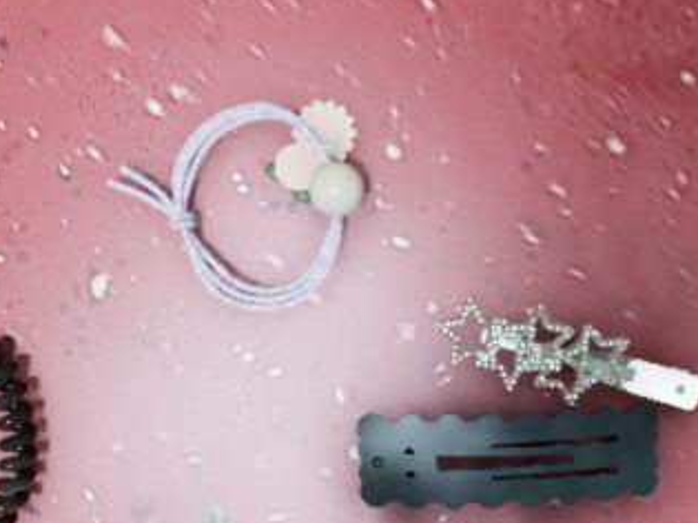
**Question:** What's the depth to the black scalloped snap clip at (x=637, y=479) (centimeters)?
**Answer:** 15.4

**Question:** Depth reading at the purple hair tie at (x=317, y=147) (centimeters)?
**Answer:** 15.6

**Question:** How much distance lies between the purple hair tie at (x=317, y=147) and the spot at pixel (x=475, y=45), point to point (centimeters)?
**Answer:** 5.1

**Question:** i need the depth for the silver star hair clip at (x=543, y=357)
Give it in centimeters.
**Answer:** 15.4

